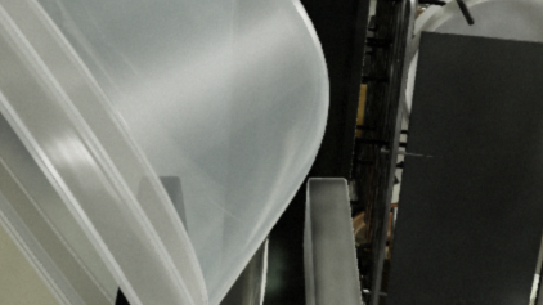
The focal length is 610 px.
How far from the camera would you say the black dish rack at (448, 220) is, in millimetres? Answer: 352
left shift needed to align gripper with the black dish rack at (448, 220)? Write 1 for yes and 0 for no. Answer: 0
